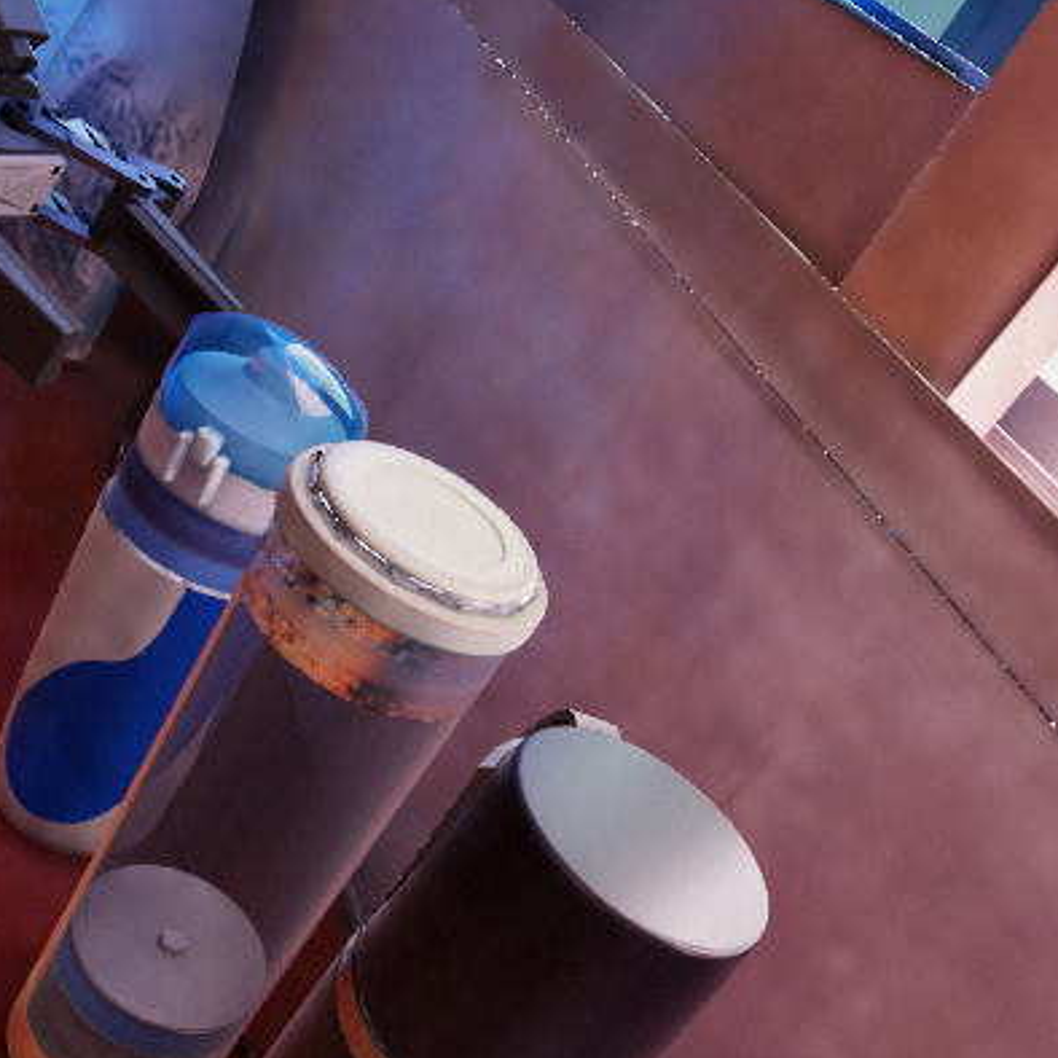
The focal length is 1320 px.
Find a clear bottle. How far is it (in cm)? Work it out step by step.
Position in the image: (132, 1048)
Edges: (127, 792), (324, 914)
Size in the image = √((324 − 127)² + (914 − 792)²) = 232 px
Actual size ≈ 6.5 cm
Depth = focal length × actual size / size in the image = 1320 × 6.5 / 232 = 37.0 cm
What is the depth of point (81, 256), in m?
0.773
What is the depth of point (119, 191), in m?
0.475
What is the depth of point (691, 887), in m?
0.236
